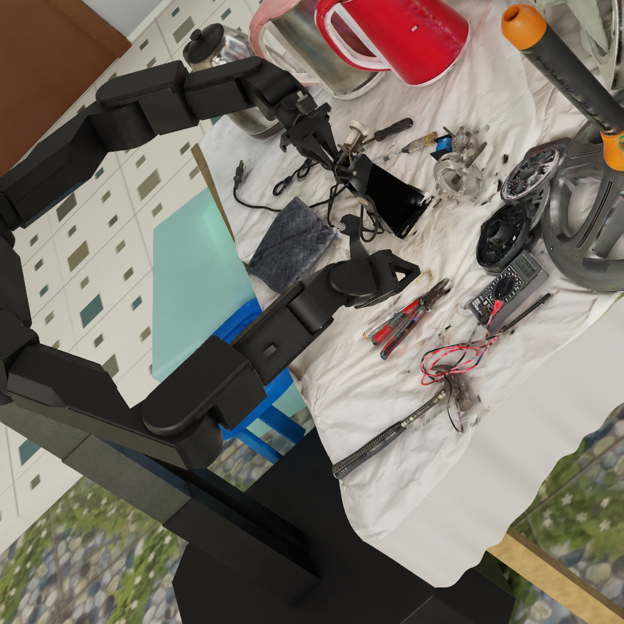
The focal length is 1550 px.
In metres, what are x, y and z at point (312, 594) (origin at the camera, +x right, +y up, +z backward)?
(0.002, -0.544, -2.990)

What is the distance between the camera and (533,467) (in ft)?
7.824

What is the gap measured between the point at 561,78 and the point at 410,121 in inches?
28.41

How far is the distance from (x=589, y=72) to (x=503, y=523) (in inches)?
27.71

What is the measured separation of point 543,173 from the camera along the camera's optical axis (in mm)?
2486

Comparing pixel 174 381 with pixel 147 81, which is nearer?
pixel 174 381

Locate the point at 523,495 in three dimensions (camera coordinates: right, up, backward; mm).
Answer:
(325, -282, -2384)

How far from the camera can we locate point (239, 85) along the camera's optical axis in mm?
2744

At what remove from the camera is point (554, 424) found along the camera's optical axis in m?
2.353

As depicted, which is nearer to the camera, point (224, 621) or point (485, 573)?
point (485, 573)

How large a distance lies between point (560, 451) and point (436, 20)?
0.889 meters

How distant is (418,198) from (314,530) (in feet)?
2.495

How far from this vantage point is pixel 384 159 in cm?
286.3

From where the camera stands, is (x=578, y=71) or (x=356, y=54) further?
(x=356, y=54)

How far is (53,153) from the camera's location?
2.741 m

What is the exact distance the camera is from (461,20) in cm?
289.3

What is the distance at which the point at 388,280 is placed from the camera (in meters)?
2.346
